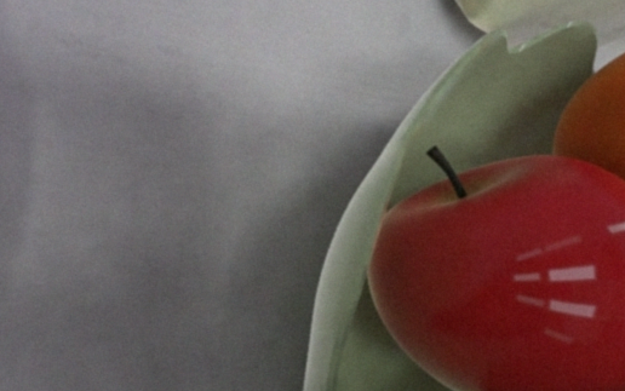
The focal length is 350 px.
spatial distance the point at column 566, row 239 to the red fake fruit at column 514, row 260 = 1.1 cm.
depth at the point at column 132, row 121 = 9.7 cm.
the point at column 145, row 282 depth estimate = 9.6 cm.
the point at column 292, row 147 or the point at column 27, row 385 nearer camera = The point at column 27, row 385.
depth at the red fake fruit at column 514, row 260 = 8.5 cm.
